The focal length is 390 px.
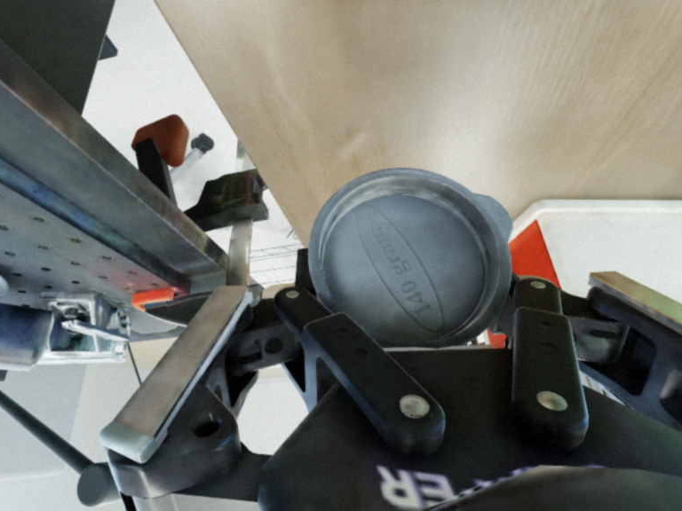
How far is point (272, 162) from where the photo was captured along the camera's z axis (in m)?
0.254

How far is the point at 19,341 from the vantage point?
0.235 meters

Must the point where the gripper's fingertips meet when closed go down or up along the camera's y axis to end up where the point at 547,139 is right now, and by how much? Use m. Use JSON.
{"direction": "up", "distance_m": 0.076}

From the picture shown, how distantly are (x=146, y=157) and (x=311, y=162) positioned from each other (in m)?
0.204

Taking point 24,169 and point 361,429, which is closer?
point 361,429

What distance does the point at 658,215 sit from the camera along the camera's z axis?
1.110 ft

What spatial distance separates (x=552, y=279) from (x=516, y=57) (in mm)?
178

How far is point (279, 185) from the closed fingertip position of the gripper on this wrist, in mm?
133

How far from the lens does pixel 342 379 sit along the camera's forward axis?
0.085m

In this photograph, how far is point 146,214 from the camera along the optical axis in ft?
0.721

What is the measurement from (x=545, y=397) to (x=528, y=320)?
28mm

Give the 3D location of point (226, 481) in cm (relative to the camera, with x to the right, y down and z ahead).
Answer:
(-2.2, 4.3, 7.1)

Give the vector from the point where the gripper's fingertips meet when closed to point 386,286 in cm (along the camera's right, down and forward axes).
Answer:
(-0.4, 0.9, -3.8)

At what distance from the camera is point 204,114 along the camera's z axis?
43.60 inches

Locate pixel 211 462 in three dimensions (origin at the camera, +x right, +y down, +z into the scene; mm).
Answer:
(-24, 38, 69)

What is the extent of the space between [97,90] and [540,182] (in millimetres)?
1142

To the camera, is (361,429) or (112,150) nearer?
(361,429)

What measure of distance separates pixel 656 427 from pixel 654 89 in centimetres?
22.6

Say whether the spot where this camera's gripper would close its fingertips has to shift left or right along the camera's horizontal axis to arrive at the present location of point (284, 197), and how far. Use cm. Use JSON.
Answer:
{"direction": "left", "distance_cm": 6.3}

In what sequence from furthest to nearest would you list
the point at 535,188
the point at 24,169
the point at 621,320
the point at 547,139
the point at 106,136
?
the point at 106,136 > the point at 535,188 > the point at 547,139 > the point at 24,169 > the point at 621,320

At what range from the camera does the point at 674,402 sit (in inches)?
4.16

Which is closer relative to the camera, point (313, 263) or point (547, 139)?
point (313, 263)

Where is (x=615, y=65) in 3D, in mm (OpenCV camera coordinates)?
(140, -98, 212)

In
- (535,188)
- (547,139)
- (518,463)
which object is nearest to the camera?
(518,463)

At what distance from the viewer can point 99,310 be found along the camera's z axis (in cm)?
29.8

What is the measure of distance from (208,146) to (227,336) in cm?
119.4

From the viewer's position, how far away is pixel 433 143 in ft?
0.827
